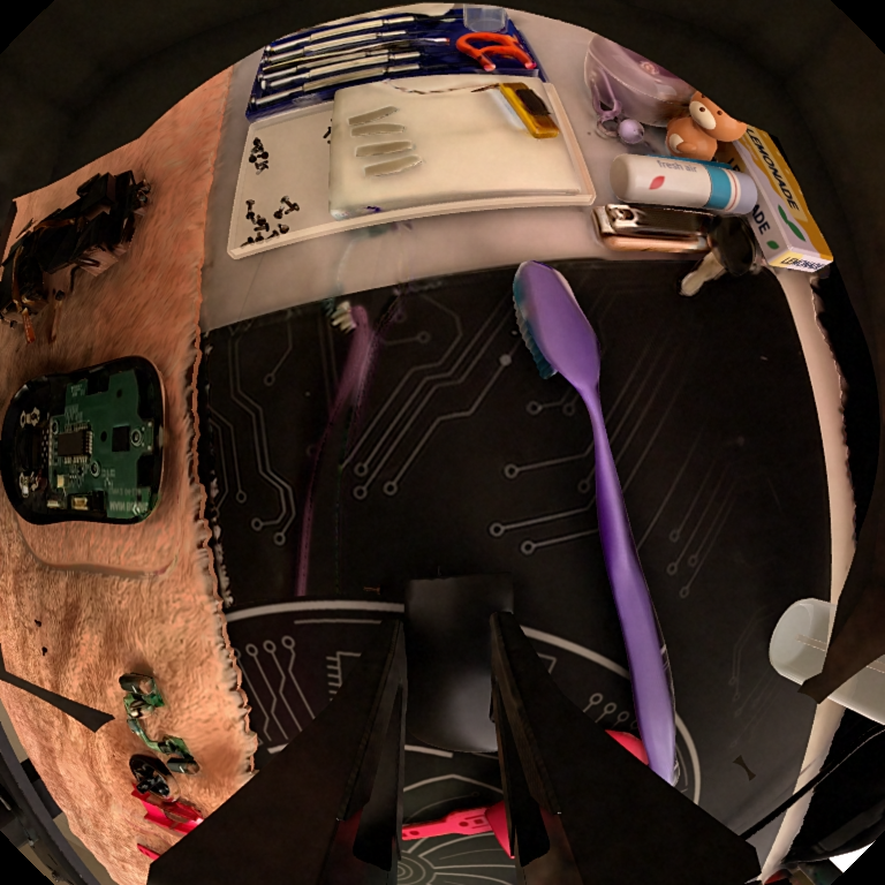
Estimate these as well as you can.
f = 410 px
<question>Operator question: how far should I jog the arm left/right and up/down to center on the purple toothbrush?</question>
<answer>23 mm to the right / 74 mm up</answer>
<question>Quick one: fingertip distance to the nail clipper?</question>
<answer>around 131 mm</answer>
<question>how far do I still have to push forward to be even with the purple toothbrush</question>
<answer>around 31 mm</answer>
